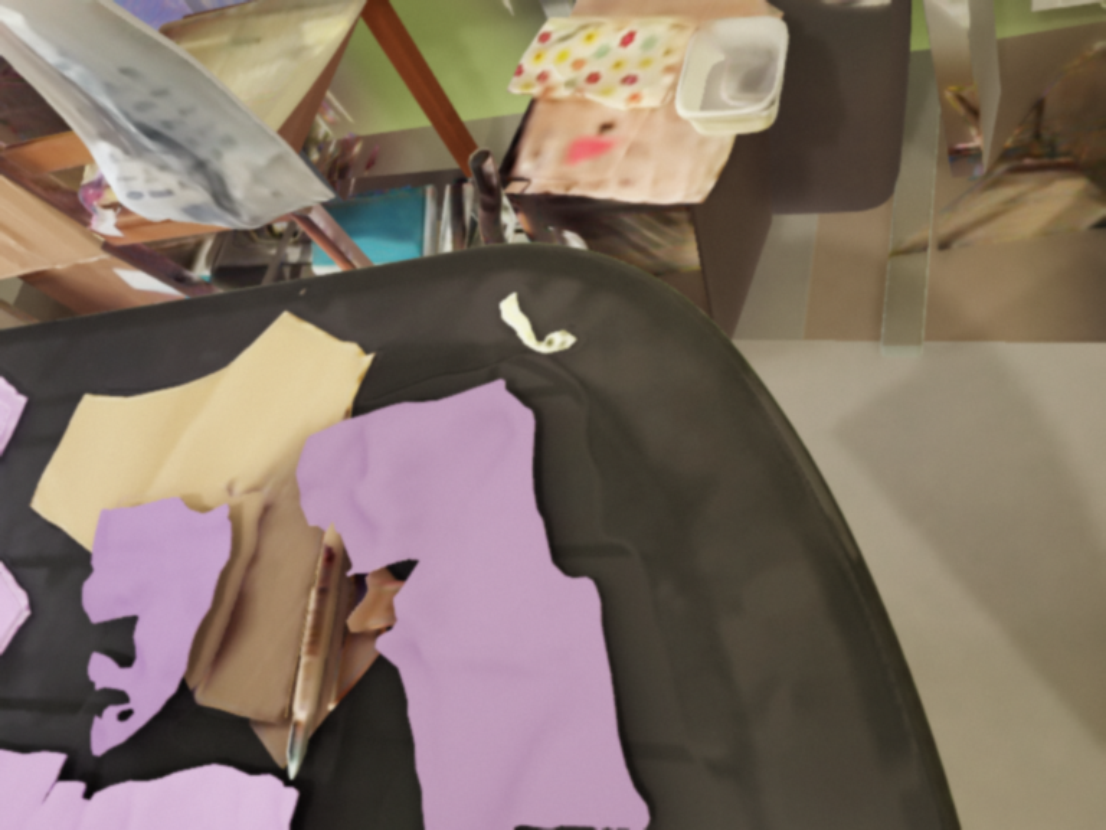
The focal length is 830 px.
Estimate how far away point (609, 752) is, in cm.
34.0
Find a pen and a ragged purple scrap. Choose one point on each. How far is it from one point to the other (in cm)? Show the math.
Pen: at (304, 709), depth ~ 40.2 cm
Ragged purple scrap: at (170, 587), depth ~ 46.4 cm
Offset in the image plane ~ 10.4 cm
Depth offset = 46.4 - 40.2 = 6.2 cm
Straight-line distance = sqrt(offset in the image plane**2 + depth offset**2) = sqrt(10.4**2 + 6.2**2) = 12.1 cm
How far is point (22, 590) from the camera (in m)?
0.531
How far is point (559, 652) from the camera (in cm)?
36.9
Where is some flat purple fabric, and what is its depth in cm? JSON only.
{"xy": [473, 703], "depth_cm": 37.7}
